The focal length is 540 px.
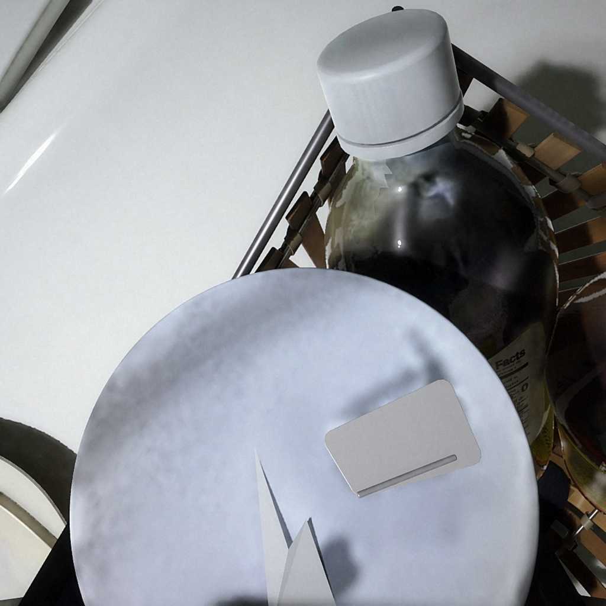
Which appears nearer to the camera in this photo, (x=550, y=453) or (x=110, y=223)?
(x=550, y=453)

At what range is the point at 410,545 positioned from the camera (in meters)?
0.09

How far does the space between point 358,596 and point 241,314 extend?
0.181 feet

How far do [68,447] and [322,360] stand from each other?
23.0 centimetres

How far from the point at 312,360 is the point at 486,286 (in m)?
0.05

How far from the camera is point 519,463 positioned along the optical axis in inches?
3.88

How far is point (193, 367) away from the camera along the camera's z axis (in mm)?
105

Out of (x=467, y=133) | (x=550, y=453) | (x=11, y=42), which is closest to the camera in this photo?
(x=467, y=133)

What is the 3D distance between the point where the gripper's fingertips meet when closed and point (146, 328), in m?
0.15

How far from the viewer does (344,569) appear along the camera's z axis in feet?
0.30

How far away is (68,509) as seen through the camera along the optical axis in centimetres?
29.8

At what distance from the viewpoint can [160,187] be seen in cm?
24.5

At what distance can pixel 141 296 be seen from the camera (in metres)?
0.26

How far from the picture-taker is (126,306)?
263mm

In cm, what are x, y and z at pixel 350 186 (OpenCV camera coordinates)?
(1.2, -3.0, 14.1)

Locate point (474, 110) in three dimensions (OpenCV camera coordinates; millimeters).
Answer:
(48, -53, 150)

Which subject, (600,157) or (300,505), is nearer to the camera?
(300,505)

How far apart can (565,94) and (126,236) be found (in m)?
0.20

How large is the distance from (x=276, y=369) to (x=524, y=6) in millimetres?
202

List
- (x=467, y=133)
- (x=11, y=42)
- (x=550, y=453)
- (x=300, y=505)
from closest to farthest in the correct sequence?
(x=300, y=505) → (x=467, y=133) → (x=550, y=453) → (x=11, y=42)

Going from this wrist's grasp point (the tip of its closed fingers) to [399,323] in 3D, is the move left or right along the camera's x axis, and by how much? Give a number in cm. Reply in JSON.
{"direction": "right", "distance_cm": 1.9}

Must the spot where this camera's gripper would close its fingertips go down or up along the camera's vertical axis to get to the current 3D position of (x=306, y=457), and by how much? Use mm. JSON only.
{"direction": "up", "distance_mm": 19}

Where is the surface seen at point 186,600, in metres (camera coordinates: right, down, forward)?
(-0.020, 0.050, 0.091)

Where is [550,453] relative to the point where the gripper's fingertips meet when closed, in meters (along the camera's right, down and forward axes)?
(0.100, 0.013, 0.080)

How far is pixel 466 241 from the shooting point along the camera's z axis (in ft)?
0.42

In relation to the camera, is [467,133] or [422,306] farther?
[467,133]

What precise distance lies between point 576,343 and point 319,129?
3.58 inches
